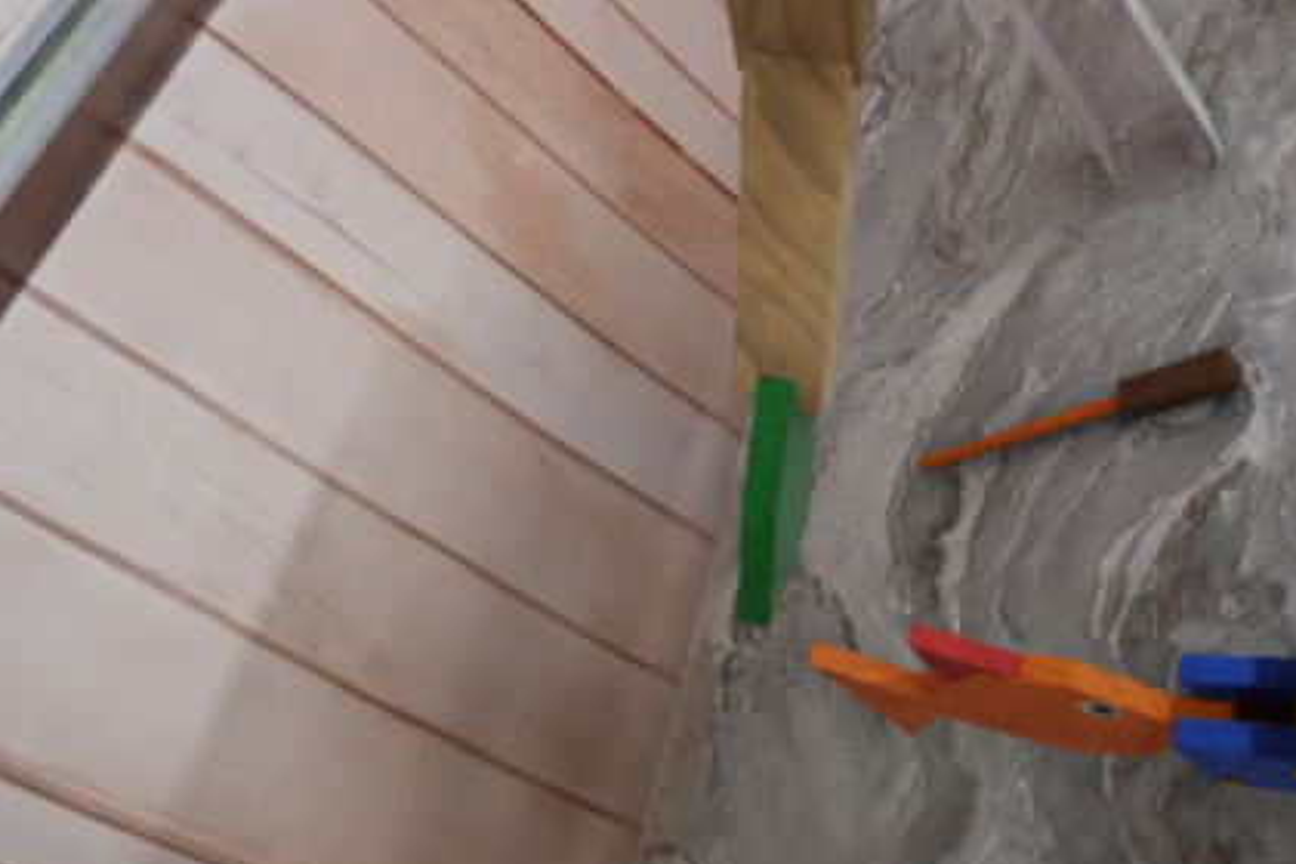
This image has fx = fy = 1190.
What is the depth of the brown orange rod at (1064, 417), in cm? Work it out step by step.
Actual span ~ 13.3 cm
Opposite edges: (919, 463), (1236, 365)
Apparent span = sqrt((1236 - 919)**2 + (463 - 365)**2) = 332 px
Depth = focal length * actual span / apparent span = 1190 * 13.3 / 332 = 47.7 cm
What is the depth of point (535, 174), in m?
0.616
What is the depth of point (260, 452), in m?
0.478
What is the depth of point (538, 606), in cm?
54.8
